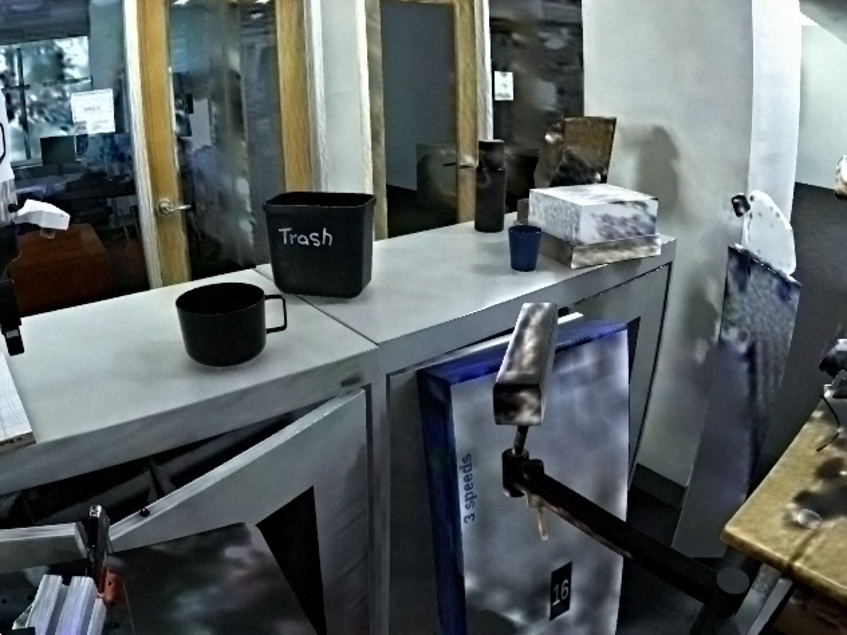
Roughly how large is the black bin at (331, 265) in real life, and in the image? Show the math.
True size ~ 18.4 cm
Opposite edges: (268, 242), (372, 246)
Size in pixels = sqrt((372 - 268)**2 + (246 - 242)**2) = 104 px
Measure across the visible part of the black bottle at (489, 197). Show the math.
True size ~ 22.9 cm
Opposite edges: (488, 232), (492, 139)
Size in pixels = sqrt((492 - 488)**2 + (232 - 139)**2) = 93 px
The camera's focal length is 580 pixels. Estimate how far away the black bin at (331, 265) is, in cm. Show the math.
Depth = focal length * true size / size in pixels = 580 * 18.4 / 104 = 102.6 cm
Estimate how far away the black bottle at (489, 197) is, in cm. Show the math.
Depth = focal length * true size / size in pixels = 580 * 22.9 / 93 = 142.8 cm
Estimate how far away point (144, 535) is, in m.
0.555
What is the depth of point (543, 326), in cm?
43.7
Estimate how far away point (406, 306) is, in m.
0.963
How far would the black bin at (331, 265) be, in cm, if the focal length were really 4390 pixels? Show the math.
Depth = focal length * true size / size in pixels = 4390 * 18.4 / 104 = 776.7 cm
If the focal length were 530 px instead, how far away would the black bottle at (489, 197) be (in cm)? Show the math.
Depth = focal length * true size / size in pixels = 530 * 22.9 / 93 = 130.5 cm
